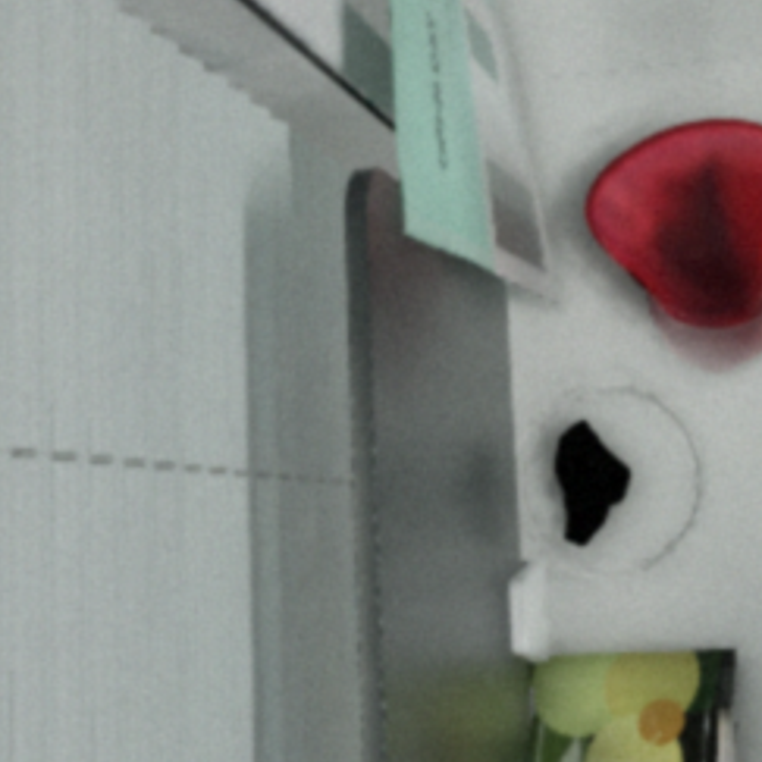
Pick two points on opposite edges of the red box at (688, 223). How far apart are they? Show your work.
Actual span ≈ 11.4 cm
Endpoints: (688, 122), (688, 363)
Span in the image = 363 - 122 = 241 px
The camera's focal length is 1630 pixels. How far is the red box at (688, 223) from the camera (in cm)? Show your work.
Distance = focal length · actual span / span in the image = 1630 · 11.4 / 241 = 77.1 cm
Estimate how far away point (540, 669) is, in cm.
75.3
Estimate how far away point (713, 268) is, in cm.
75.8
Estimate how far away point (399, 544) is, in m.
0.555
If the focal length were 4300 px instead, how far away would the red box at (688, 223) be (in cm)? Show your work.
Distance = focal length · actual span / span in the image = 4300 · 11.4 / 241 = 203.4 cm
